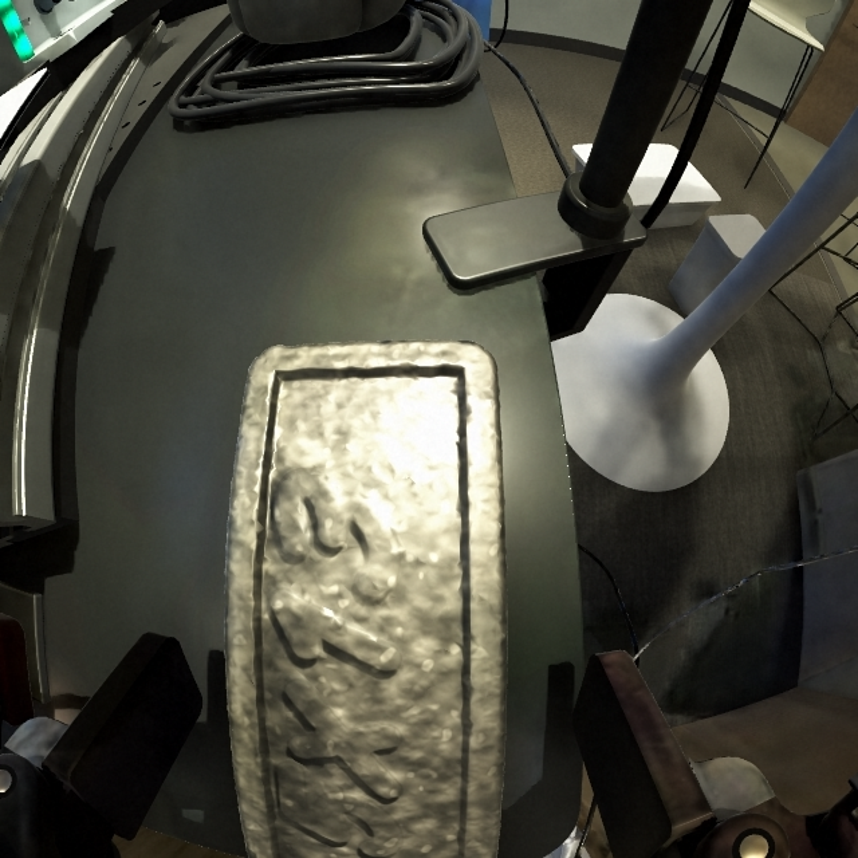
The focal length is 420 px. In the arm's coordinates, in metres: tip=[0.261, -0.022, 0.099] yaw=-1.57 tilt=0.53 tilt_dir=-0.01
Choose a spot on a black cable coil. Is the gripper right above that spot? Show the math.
Black cable coil: at (389, 85)
Going straight down, the gripper lands at: (383, 648)
Error right in the image ≈ -0.007 m
Error up in the image ≈ 0.206 m
Image right, in the arm's axes = (cos(yaw), sin(yaw)) = (cos(-1.57), sin(-1.57)) = (0.001, -1.000)
Image up, in the arm's axes = (-sin(yaw), cos(yaw)) = (1.000, 0.001)
Move = error right × image right + error up × image up = -0.007 × (0.001, -1.000) + 0.206 × (1.000, 0.001) = (0.206, 0.007) m
Goal = tip + move = (0.261, -0.022) + (0.206, 0.007) = (0.467, -0.015) m
Distance to move = √(0.206² + 0.007²) = 0.206 m
Lined up (within 0.02 m)? 0.206 ≥ 0.02, so no
